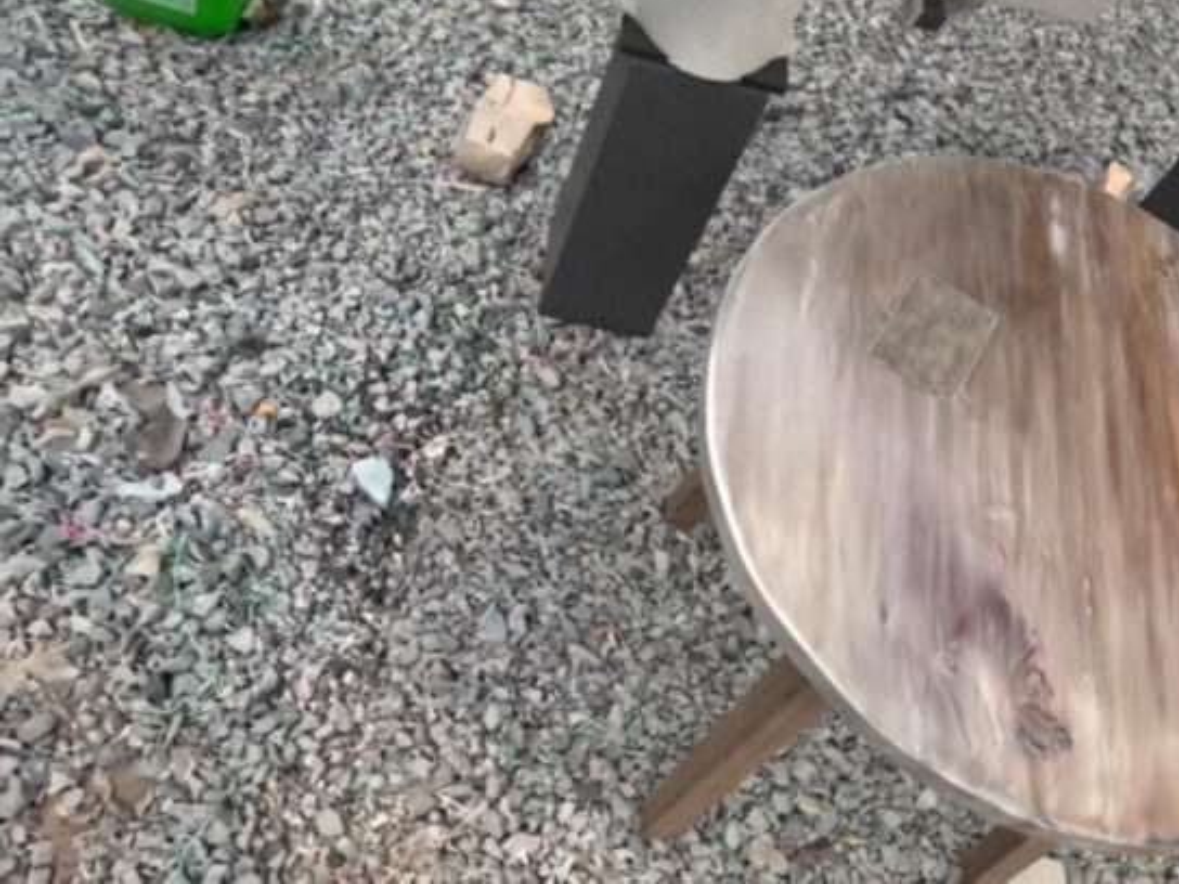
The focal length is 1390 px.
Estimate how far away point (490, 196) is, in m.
1.76
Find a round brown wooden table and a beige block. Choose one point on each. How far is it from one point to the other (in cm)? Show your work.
Round brown wooden table: pixel (1034, 605), depth ~ 101.5 cm
Beige block: pixel (516, 105), depth ~ 181.5 cm
Gap in the image plane ~ 70.2 cm
Depth gap = 181.5 - 101.5 = 80.0 cm
Straight-line distance = sqrt(gap in the image plane**2 + depth gap**2) = sqrt(70.2**2 + 80.0**2) = 106.4 cm
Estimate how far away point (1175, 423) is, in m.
1.16
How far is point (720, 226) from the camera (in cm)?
185.8
